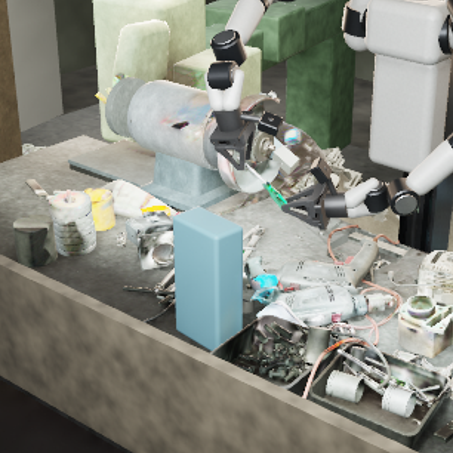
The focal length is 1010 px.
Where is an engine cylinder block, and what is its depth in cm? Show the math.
Location: (427, 338)
Endpoints: (429, 297), (429, 358)
Span in pixels = 358 − 297 = 61 px
Real span ≈ 11.8 cm
Depth = focal length × real span ÷ span in pixels = 1010 × 11.8 ÷ 61 = 195.4 cm
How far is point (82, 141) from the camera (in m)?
2.895
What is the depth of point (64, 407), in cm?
181.8
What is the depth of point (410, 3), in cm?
225.0
